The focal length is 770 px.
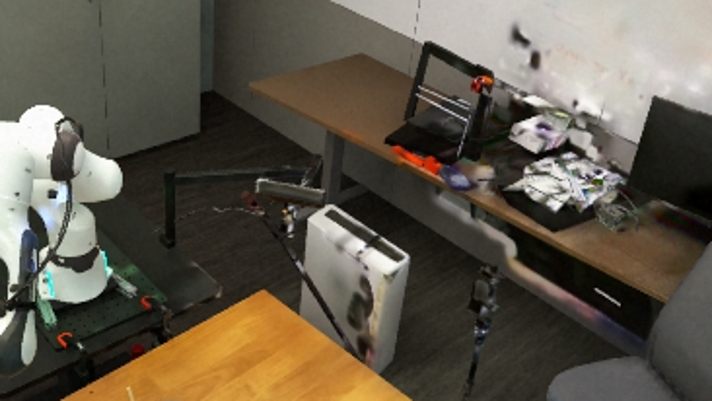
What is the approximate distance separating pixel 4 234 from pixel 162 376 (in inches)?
26.84

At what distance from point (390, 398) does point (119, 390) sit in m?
0.660

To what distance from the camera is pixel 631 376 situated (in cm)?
240.8

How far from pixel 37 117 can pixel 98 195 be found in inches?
11.95

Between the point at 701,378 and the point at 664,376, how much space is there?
0.190 meters

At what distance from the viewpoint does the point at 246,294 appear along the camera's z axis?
341.4cm

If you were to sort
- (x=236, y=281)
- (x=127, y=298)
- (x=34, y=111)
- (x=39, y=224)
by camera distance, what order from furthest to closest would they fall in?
(x=236, y=281)
(x=39, y=224)
(x=127, y=298)
(x=34, y=111)

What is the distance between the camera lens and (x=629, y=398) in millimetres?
2328

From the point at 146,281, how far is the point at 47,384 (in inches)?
38.99

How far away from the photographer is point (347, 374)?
2053mm

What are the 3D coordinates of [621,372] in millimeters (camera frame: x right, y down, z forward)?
(837, 541, 2418)

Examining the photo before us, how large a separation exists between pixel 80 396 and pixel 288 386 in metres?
0.491

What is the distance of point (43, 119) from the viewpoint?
5.456 ft

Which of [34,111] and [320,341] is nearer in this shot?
[34,111]

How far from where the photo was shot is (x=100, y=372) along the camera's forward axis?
9.544 feet

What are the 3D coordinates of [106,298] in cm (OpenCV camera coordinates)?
(-66.0, 25.8, 213.0)

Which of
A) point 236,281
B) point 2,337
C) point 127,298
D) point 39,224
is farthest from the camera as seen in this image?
point 236,281

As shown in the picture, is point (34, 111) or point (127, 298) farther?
point (127, 298)

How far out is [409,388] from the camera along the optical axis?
3.048 m

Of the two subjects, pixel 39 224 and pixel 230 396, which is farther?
pixel 39 224

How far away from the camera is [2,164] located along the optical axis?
1.475 m

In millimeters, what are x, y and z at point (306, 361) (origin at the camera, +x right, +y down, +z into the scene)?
(-127, 420, 2082)

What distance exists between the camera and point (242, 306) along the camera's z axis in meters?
2.234
